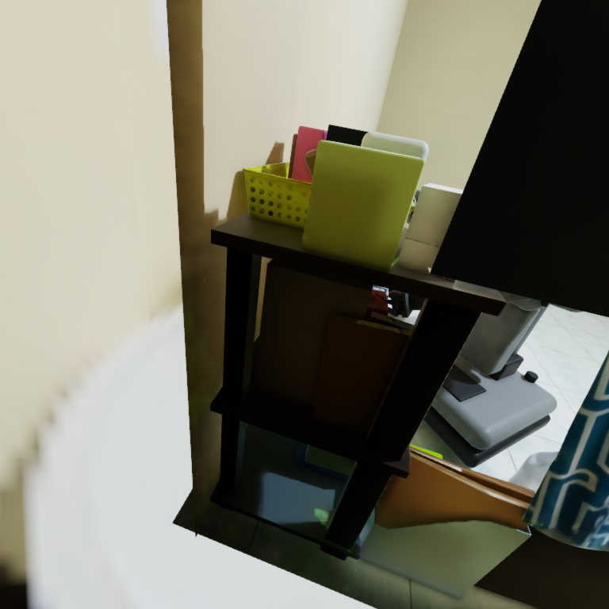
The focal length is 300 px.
At what distance from the camera does the grey-green panel at x=470, y=545 appear, in millimetres?
Answer:
Looks like 611 mm.
Let me know the depth of the spot at x=496, y=572. Measure in millimetres.
Answer:
Looks like 693 mm.
The reddish-brown box at x=357, y=354 or the yellow-green container at x=346, y=218: which one is nearer the camera?
Answer:
Pretty sure it's the yellow-green container.
Which one is more in the foreground, the spot at x=474, y=260 or the spot at x=289, y=206?
Answer:
That would be the spot at x=474, y=260.
is the spot at x=524, y=143 behind the spot at x=534, y=430 depth-wise
Answer:
No.
How long would a straight line from the spot at x=289, y=206 to the grey-green panel at x=470, y=545 be, in millimetres?
Answer:
Straight line: 758 mm.
Of the spot at x=381, y=27 and the spot at x=437, y=481, which is a longer way from the camera?
Answer:
My answer is the spot at x=381, y=27.
Between the reddish-brown box at x=357, y=354 and the yellow-green container at x=346, y=218, how far is it, in millimetres?
Answer:
Best guess: 232 mm.
